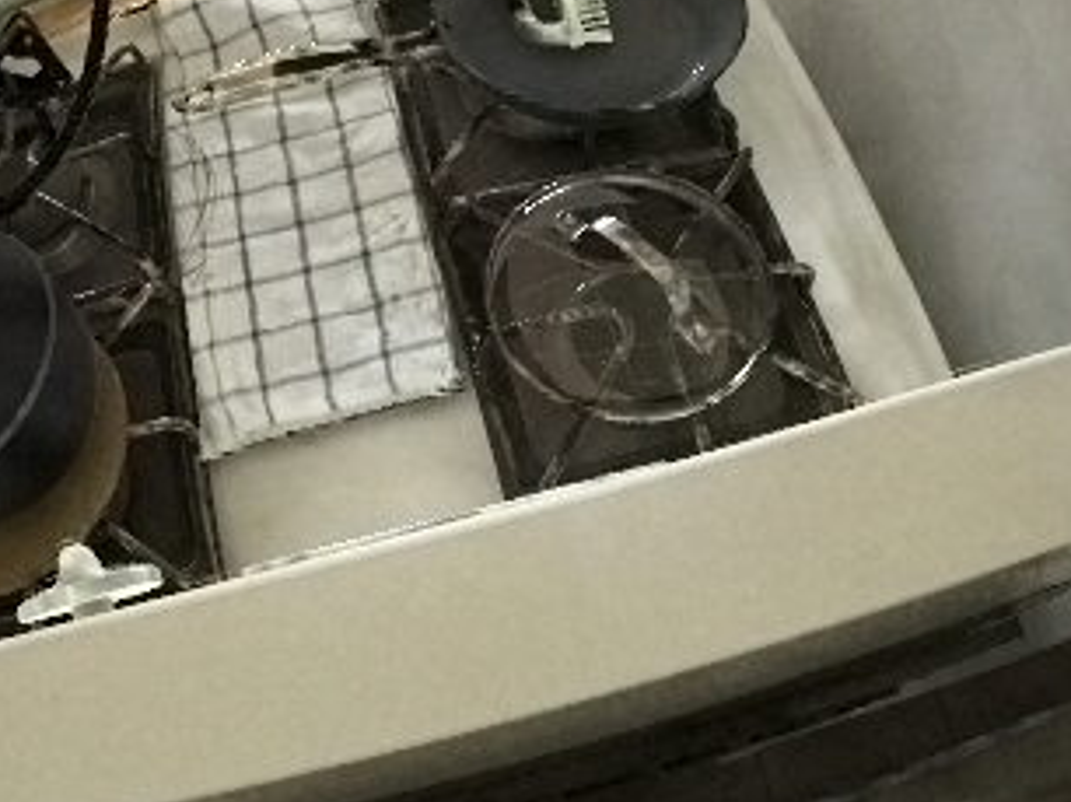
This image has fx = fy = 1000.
Edge to edge, how wide is the glass pot lid near (x=691, y=285)? Reply in plain English.
=> 6.7 inches or so.
Depth check: which is nearer the camera, the frying pan near (x=694, y=22) or the glass pot lid near (x=691, y=285)? Reply in plain English.
=> The glass pot lid is closer to the camera.
